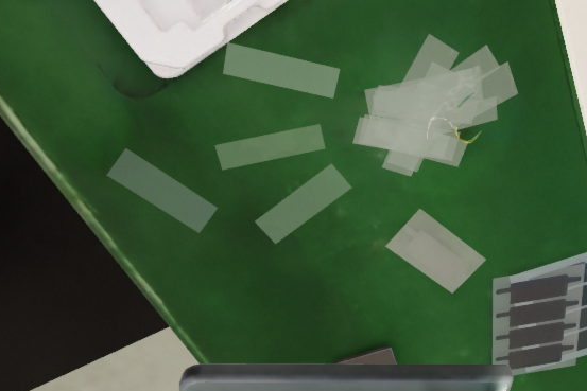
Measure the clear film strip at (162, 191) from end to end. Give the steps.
Actual size: about 6.3 cm
Edges: (115, 161), (208, 220)
Apparent size = sqrt((208 - 115)^2 + (220 - 161)^2) = 110 px
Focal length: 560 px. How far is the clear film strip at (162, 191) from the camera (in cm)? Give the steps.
Depth = focal length * actual size / apparent size = 560 * 6.3 / 110 = 32.1 cm
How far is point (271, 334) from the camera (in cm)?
40.0
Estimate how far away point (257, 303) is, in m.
0.39
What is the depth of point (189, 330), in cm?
39.1
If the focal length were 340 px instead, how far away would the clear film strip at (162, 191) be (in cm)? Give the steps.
Depth = focal length * actual size / apparent size = 340 * 6.3 / 110 = 19.5 cm
